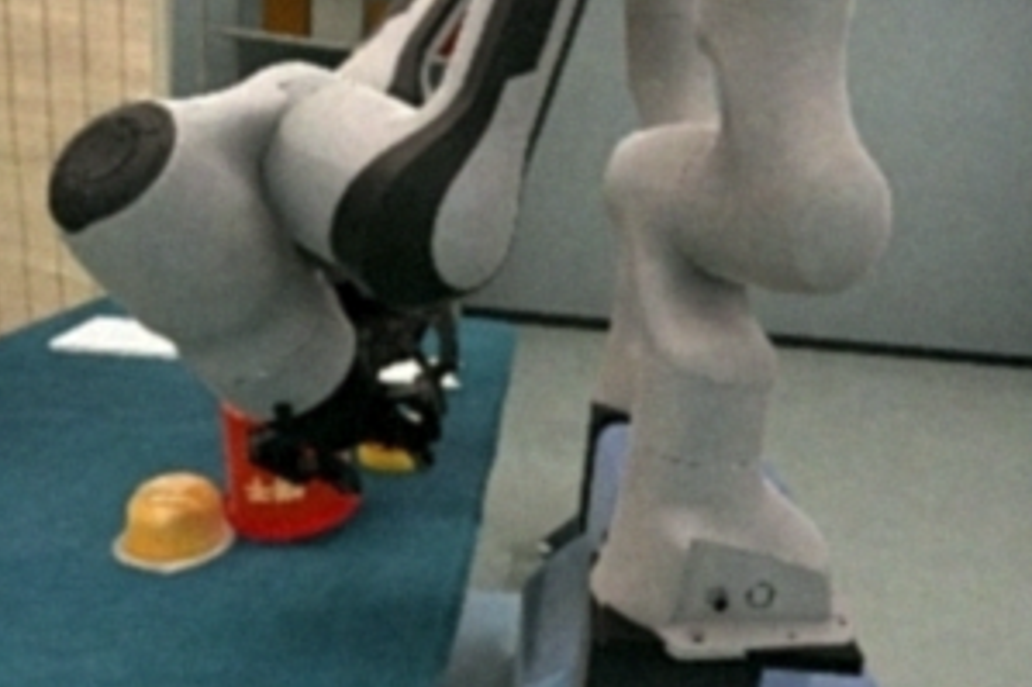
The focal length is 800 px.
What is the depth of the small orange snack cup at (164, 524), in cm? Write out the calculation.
Real size ≈ 9.7 cm
Edges: (114, 539), (220, 509)
Size in pixels = sqrt((220 - 114)^2 + (539 - 509)^2) = 110 px
Depth = focal length * real size / size in pixels = 800 * 9.7 / 110 = 70.5 cm
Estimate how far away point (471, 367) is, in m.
1.262
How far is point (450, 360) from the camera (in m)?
0.749
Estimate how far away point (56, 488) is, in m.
0.748
